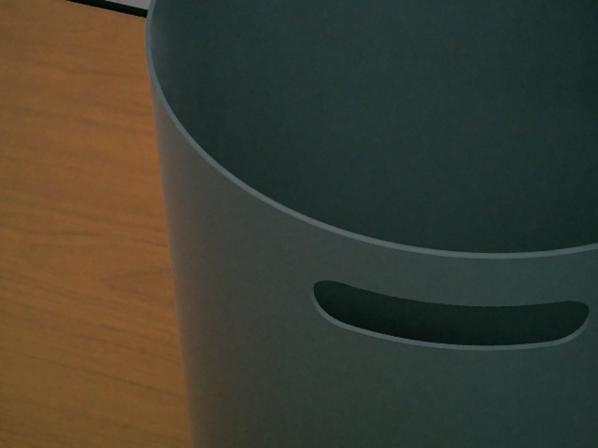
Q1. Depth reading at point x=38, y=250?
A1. ~44.4 inches

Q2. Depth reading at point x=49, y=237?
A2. ~44.7 inches

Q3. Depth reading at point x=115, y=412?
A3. ~41.3 inches

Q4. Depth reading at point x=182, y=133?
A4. ~29.3 inches

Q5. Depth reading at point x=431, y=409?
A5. ~29.8 inches

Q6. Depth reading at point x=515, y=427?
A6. ~30.1 inches

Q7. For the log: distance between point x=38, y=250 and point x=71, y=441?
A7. ~5.1 inches

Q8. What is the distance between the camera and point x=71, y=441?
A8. ~40.7 inches

